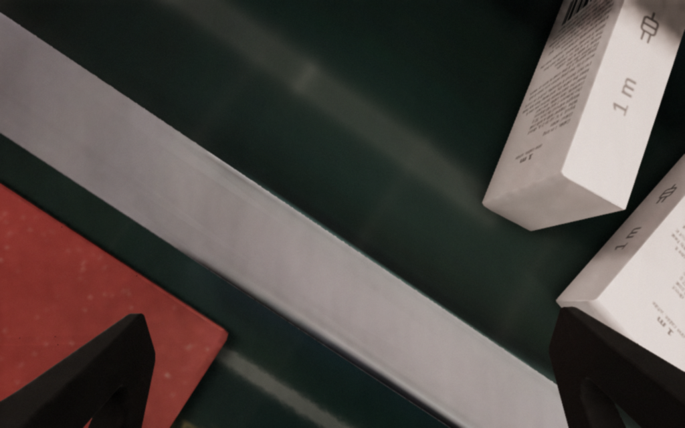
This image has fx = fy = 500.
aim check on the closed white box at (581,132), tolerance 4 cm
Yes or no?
no
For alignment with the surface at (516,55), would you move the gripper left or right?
right
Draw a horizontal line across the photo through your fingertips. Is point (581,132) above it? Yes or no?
yes
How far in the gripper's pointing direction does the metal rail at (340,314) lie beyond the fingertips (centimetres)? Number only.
7.3
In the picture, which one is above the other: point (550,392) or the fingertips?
the fingertips
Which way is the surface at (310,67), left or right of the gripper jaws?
left
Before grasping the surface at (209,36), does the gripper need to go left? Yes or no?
yes
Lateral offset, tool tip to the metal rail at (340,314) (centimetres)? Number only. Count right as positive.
-0.2
